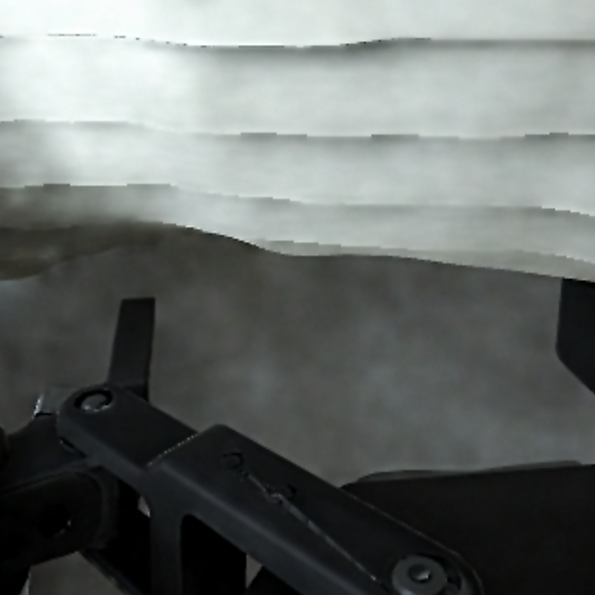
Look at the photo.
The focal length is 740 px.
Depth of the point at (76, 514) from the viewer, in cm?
10.7 cm

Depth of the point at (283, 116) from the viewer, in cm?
8.4 cm

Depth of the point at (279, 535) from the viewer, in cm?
8.0 cm

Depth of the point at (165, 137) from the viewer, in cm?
9.2 cm

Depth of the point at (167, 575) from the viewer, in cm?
9.7 cm

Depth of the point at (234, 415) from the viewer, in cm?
24.5 cm

